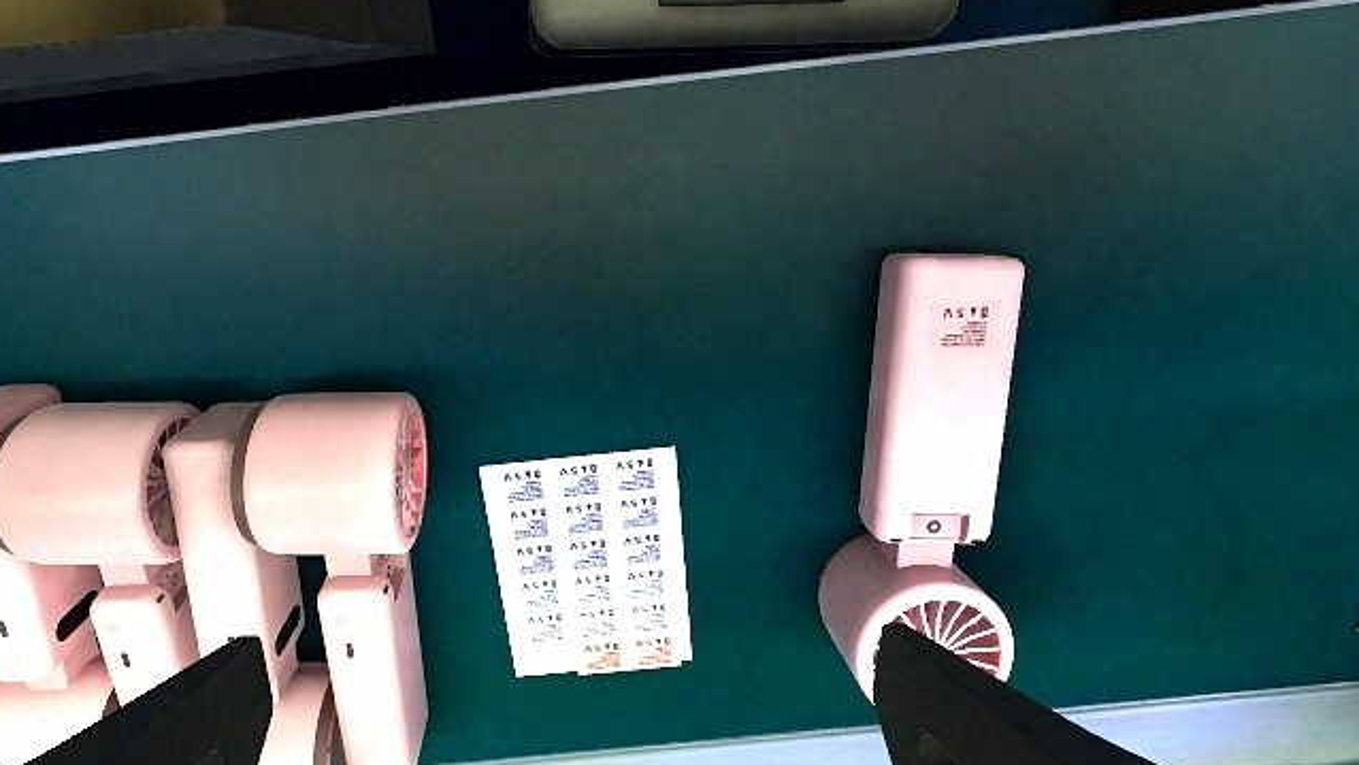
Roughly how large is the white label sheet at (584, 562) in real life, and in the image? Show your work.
True size ≈ 8.3 cm
Edge pixels: (498, 571), (683, 553)
Size in pixels = √((683 − 498)² + (571 − 553)²) = 186 px
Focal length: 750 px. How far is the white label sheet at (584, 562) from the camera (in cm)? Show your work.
Depth = focal length × true size ÷ size in pixels = 750 × 8.3 ÷ 186 = 33.5 cm
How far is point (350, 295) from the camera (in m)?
0.292
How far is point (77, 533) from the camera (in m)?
0.257
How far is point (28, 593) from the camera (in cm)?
28.3
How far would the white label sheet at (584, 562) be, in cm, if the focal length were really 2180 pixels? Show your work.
Depth = focal length × true size ÷ size in pixels = 2180 × 8.3 ÷ 186 = 97.3 cm
